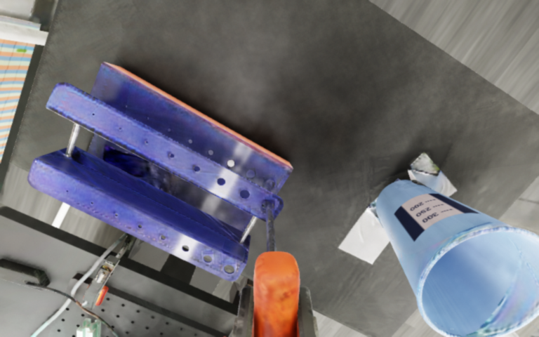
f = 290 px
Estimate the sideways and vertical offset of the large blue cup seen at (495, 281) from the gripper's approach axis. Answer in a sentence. To line the gripper up with the large blue cup seen at (495, 281) in its own frame, it should move 0.17 m right and 0.05 m down.
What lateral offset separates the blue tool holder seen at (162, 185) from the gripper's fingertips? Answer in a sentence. Laterally, the blue tool holder lies away from the gripper tips by 0.12 m left.
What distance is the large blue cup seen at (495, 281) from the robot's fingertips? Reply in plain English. Distance from the fingertips to the large blue cup: 0.20 m.
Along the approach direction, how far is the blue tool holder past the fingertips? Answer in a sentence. Ignoring sideways offset, the blue tool holder is ahead of the fingertips along the tool axis by 0.19 m.
